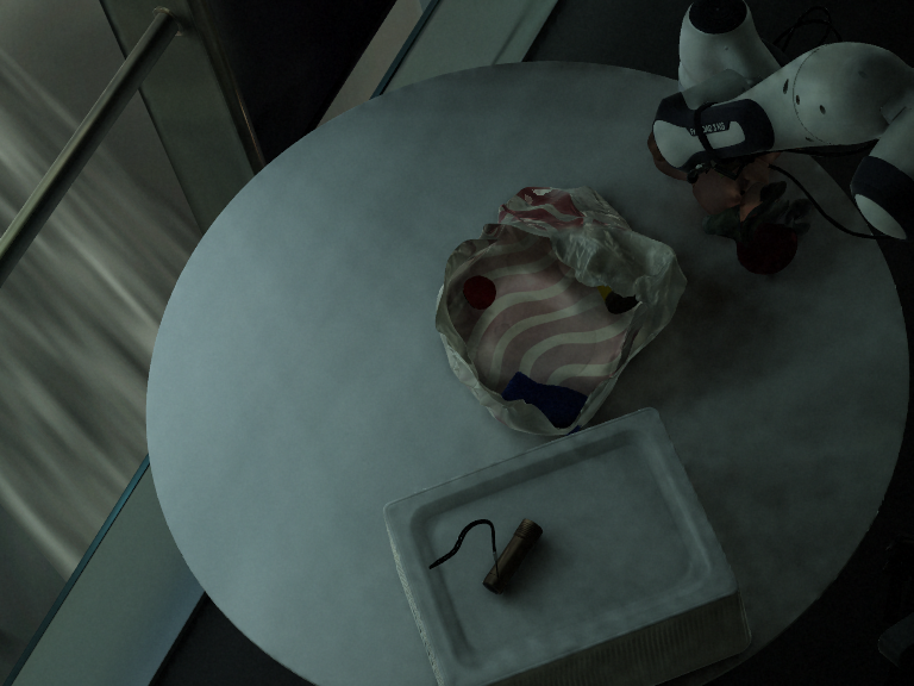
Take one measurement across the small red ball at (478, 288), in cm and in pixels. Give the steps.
True size ≈ 4.5 cm
Edges: (472, 276), (487, 307)
Size in the image = sqrt((487 - 472)^2 + (307 - 276)^2) = 34 px
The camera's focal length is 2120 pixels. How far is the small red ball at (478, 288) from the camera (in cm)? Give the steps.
Depth = focal length * true size / size in the image = 2120 * 4.5 / 34 = 280.6 cm
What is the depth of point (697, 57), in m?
2.53
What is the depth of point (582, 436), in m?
2.52
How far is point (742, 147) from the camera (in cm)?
236.6
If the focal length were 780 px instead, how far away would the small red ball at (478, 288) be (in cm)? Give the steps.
Depth = focal length * true size / size in the image = 780 * 4.5 / 34 = 103.2 cm
